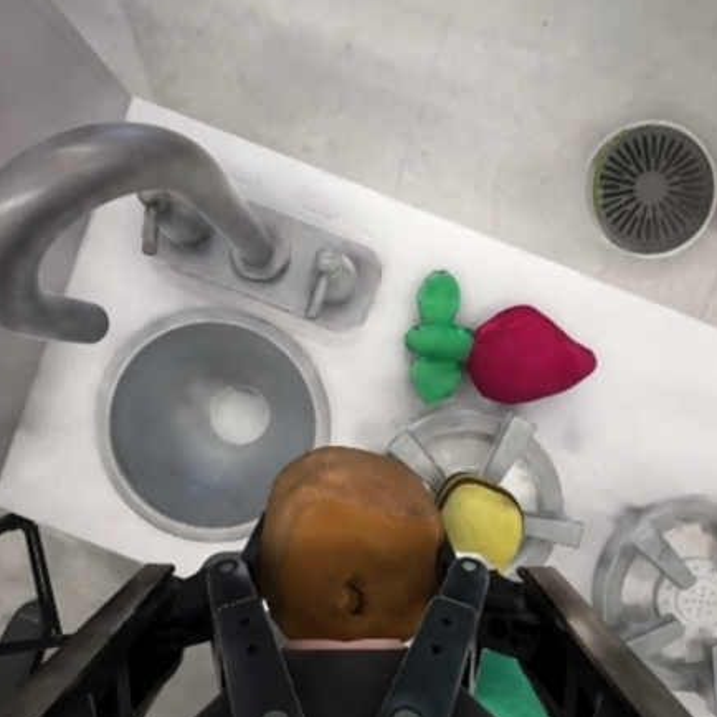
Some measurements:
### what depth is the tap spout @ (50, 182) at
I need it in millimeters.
The distance between the lens and the tap spout @ (50, 182) is 106 mm.

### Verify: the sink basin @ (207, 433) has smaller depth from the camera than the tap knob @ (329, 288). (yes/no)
no

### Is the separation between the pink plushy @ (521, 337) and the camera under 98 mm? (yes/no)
no

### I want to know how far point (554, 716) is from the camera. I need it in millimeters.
The estimated depth of point (554, 716) from the camera is 100 mm.

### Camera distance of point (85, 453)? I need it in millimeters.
The distance between the lens and point (85, 453) is 267 mm.

